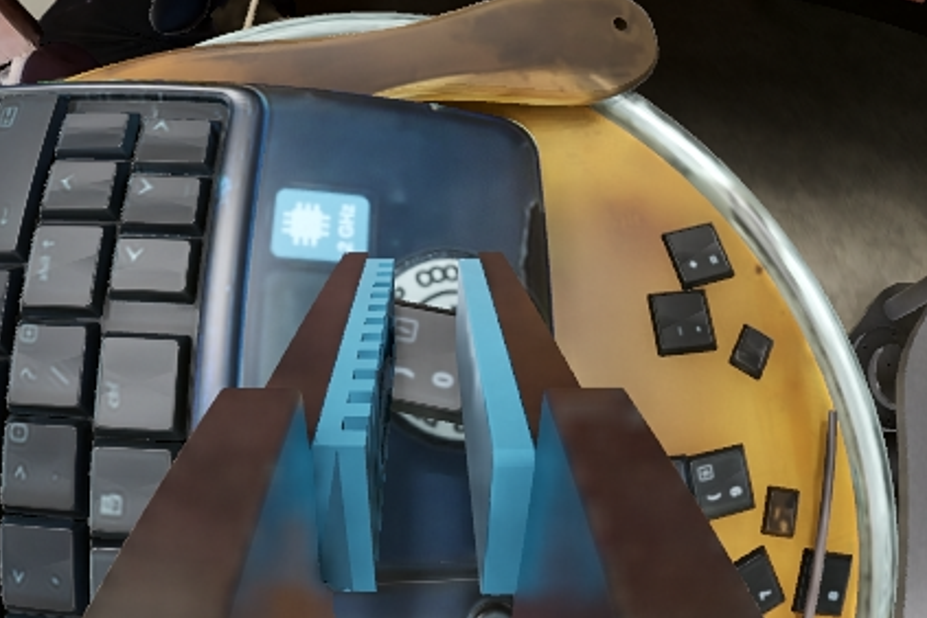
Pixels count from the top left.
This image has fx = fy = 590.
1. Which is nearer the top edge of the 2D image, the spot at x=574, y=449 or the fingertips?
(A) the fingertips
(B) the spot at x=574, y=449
(A)
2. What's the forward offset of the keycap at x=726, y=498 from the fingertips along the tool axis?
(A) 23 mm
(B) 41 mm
(A)
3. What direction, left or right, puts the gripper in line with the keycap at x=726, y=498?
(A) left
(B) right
(B)
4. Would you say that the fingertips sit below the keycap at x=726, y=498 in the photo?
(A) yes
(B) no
(B)
